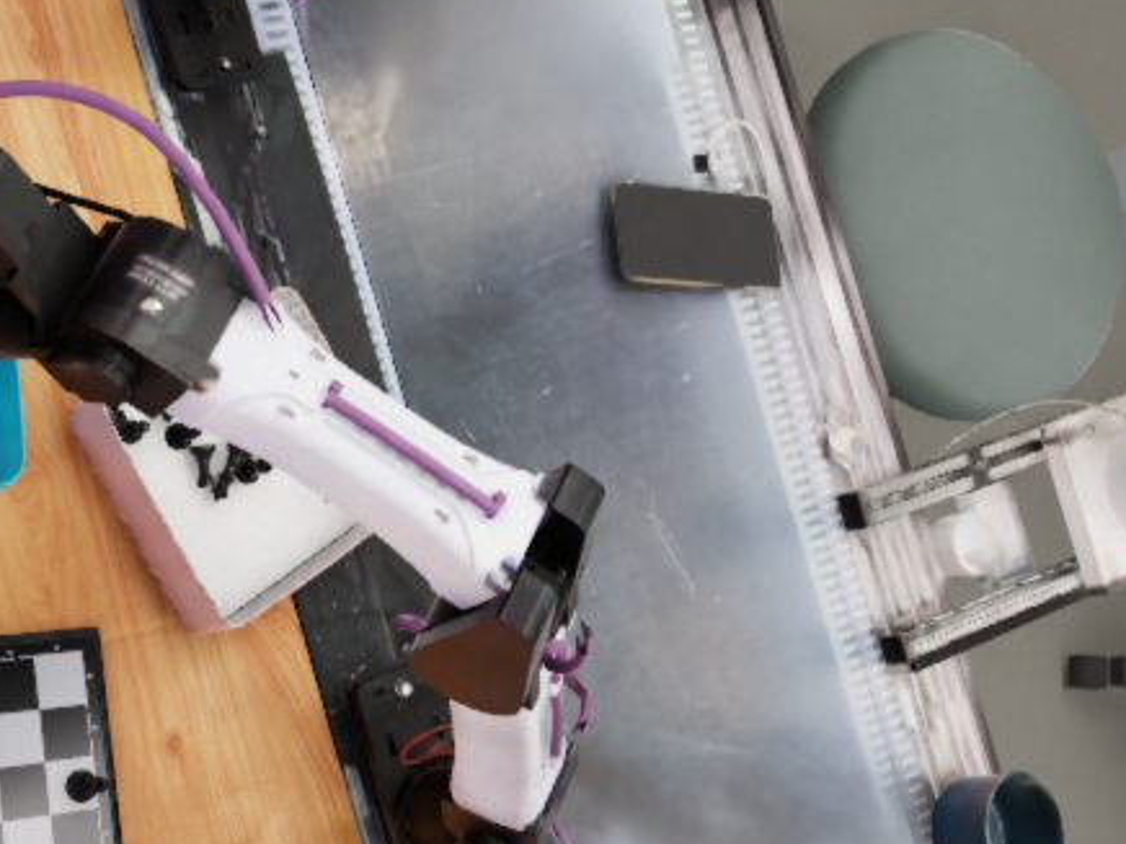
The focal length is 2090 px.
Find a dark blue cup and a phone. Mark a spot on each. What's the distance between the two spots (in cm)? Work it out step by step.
Dark blue cup: at (980, 824), depth ≈ 161.4 cm
Phone: at (680, 220), depth ≈ 162.4 cm
Difference in the image plane ≈ 52.0 cm
Depth difference = 162.4 - 161.4 = 1.0 cm
Straight-line distance = sqrt(difference in the image plane^2 + depth difference^2) = sqrt(52.0^2 + 1.0^2) = 52.0 cm
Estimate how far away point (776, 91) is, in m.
1.729
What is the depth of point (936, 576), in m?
1.721
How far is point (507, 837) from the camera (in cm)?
127.2
